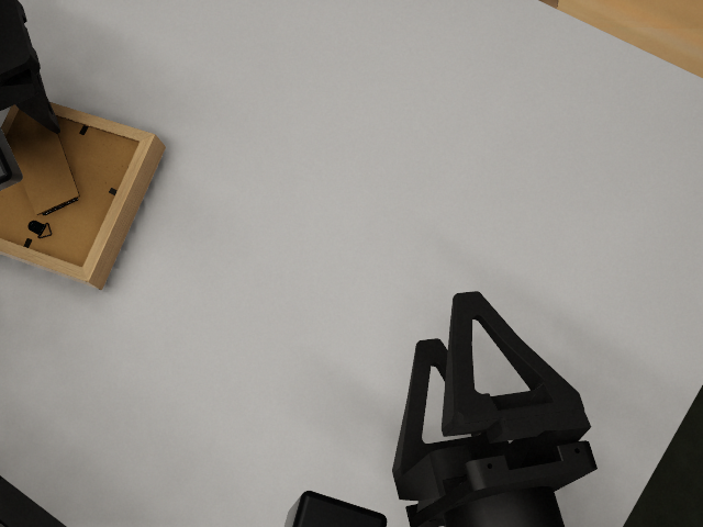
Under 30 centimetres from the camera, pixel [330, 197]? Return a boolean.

False

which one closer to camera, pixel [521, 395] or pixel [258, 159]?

pixel [521, 395]

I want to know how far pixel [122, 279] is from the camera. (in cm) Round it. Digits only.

64

